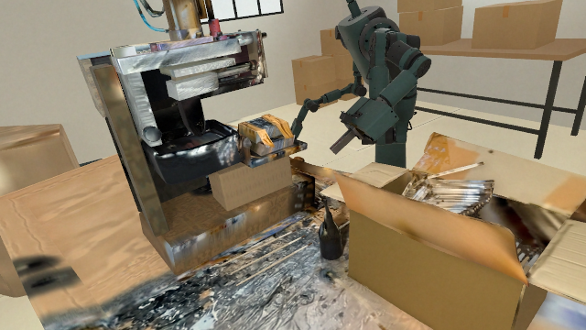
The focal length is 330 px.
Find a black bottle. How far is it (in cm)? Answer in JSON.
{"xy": [332, 252], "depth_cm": 72.8}
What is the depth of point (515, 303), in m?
0.447
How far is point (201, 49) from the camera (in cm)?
66.9
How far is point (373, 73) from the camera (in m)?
1.078
